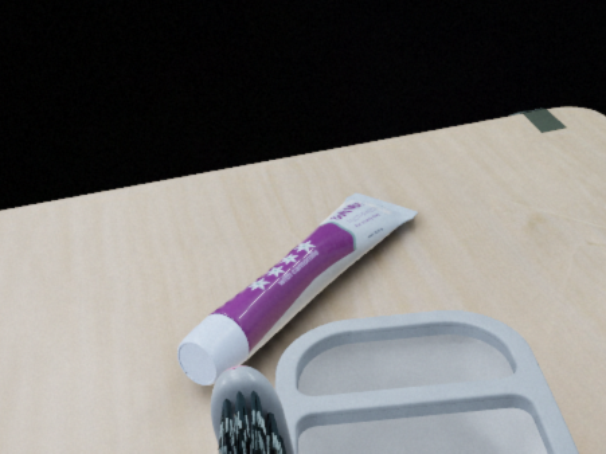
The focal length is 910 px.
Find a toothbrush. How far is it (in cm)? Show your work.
Pixel: (254, 404)
Edges: (212, 422), (281, 405)
Apparent span = √((281 - 212)² + (422 - 405)²) = 71 px
True span ≈ 1.3 cm
Distance = focal length · true span / apparent span = 910 · 1.3 / 71 = 16.7 cm
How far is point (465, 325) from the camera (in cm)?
29.1
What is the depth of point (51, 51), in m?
1.561
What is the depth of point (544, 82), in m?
1.779
